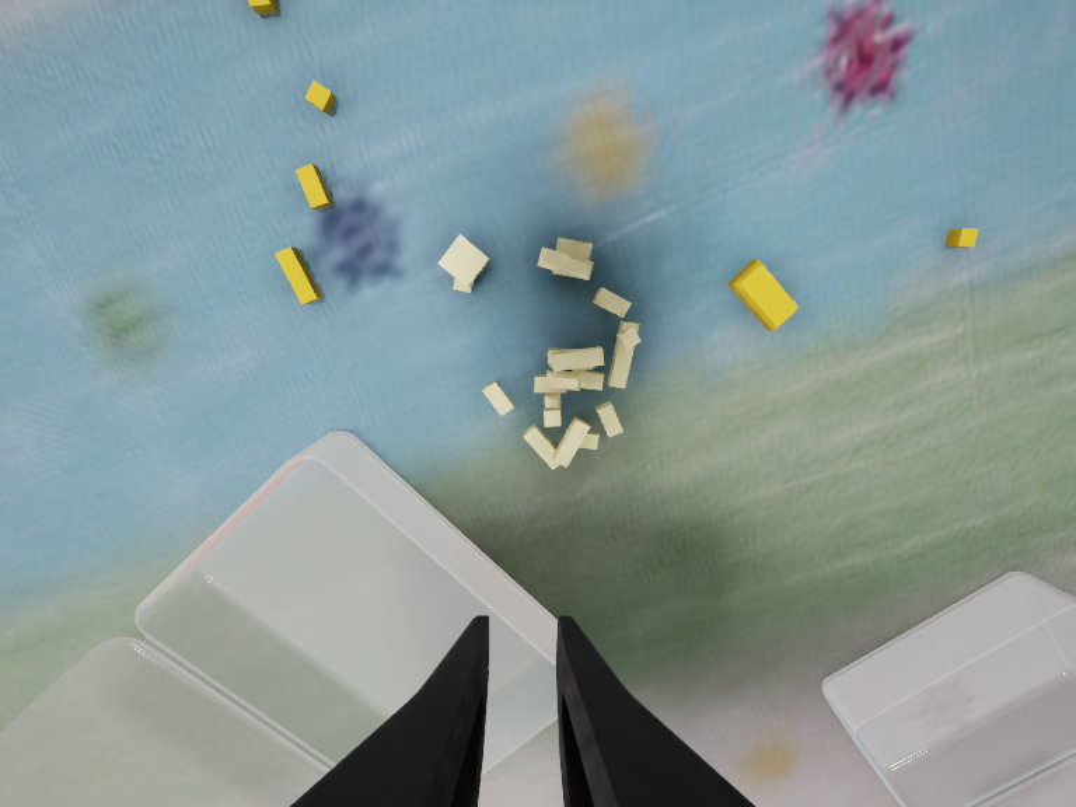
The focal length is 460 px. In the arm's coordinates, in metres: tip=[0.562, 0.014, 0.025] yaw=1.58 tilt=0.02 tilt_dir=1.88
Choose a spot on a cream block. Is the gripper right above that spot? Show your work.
Cream block: at (565, 357)
Where the gripper would land: (522, 561)
Offset right in the picture ≈ 0.010 m
Offset up in the picture ≈ 0.061 m
Picture right, in the arm's axes = (cos(yaw), sin(yaw)) = (cos(1.58), sin(1.58)) = (-0.009, 1.000)
Picture up, in the arm's axes = (-sin(yaw), cos(yaw)) = (-1.000, -0.009)
Move = offset right × picture right + offset up × picture up = 0.010 × (-0.009, 1.000) + 0.061 × (-1.000, -0.009) = (-0.061, 0.009) m
Target = tip + move = (0.562, 0.014) + (-0.061, 0.009) = (0.501, 0.023) m
Length of the move = √((-0.061)² + 0.009²) = 0.062 m
Lined up (within 0.02 m)? 0.062 ≥ 0.02, so no
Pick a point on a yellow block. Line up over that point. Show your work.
Yellow block: at (754, 294)
Where the gripper would land: (522, 561)
Offset right in the picture ≈ 0.055 m
Offset up in the picture ≈ 0.075 m
Picture right, in the arm's axes = (cos(yaw), sin(yaw)) = (cos(1.58), sin(1.58)) = (-0.009, 1.000)
Picture up, in the arm's axes = (-sin(yaw), cos(yaw)) = (-1.000, -0.009)
Move = offset right × picture right + offset up × picture up = 0.055 × (-0.009, 1.000) + 0.075 × (-1.000, -0.009) = (-0.075, 0.054) m
Target = tip + move = (0.562, 0.014) + (-0.075, 0.054) = (0.487, 0.068) m
Length of the move = √((-0.075)² + 0.054²) = 0.092 m
Lined up before the move (within 0.02 m)? 0.092 ≥ 0.02, so no
